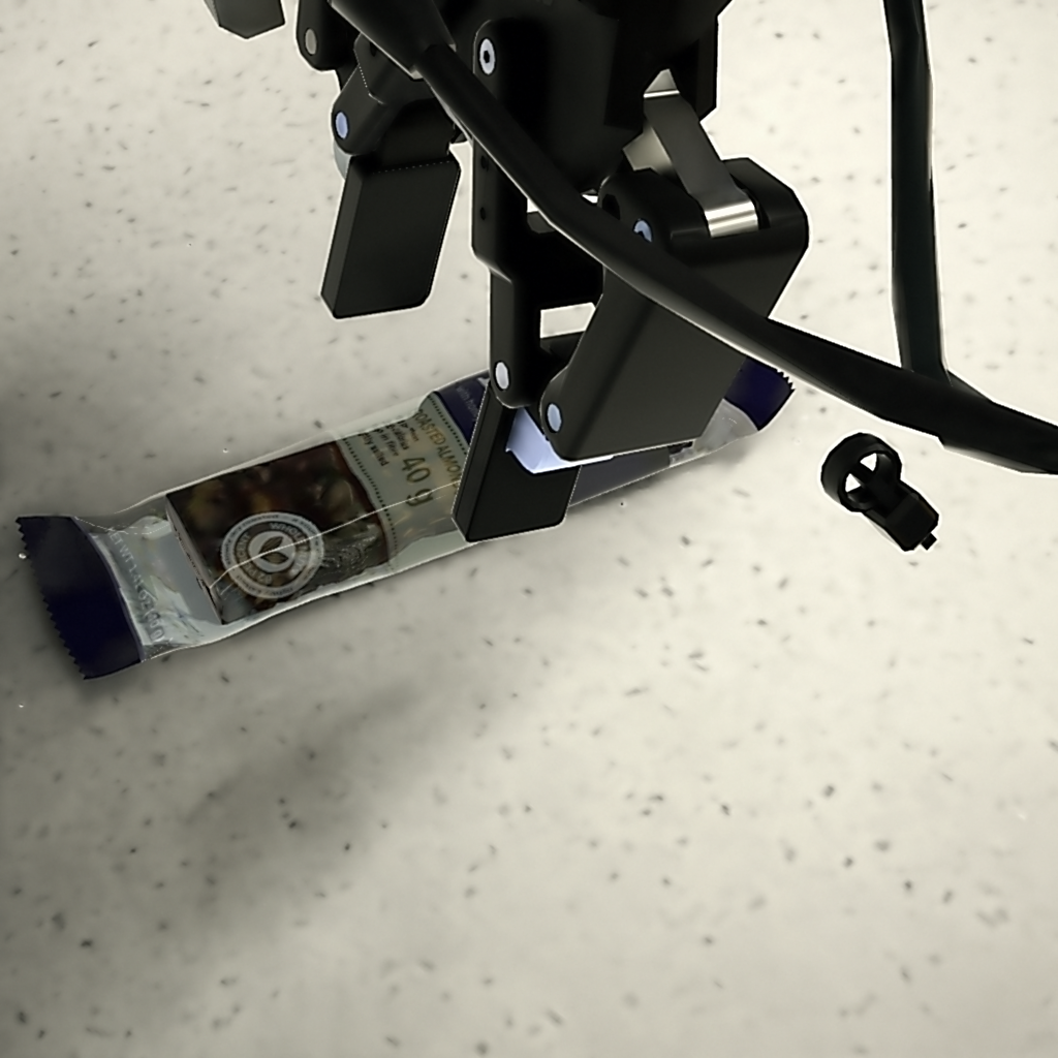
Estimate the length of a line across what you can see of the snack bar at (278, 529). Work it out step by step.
True size ≈ 3.2 cm
Edge pixels: (256, 458), (301, 603)
Size in the image = √((301 − 256)² + (603 − 458)²) = 152 px
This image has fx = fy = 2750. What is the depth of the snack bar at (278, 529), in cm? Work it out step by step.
Depth = focal length × true size / size in the image = 2750 × 3.2 / 152 = 57.9 cm
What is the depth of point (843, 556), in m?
0.571
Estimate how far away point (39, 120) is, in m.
0.652
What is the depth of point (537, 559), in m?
0.570
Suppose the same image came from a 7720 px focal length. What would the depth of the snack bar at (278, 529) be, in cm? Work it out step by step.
Depth = focal length × true size / size in the image = 7720 × 3.2 / 152 = 162.5 cm
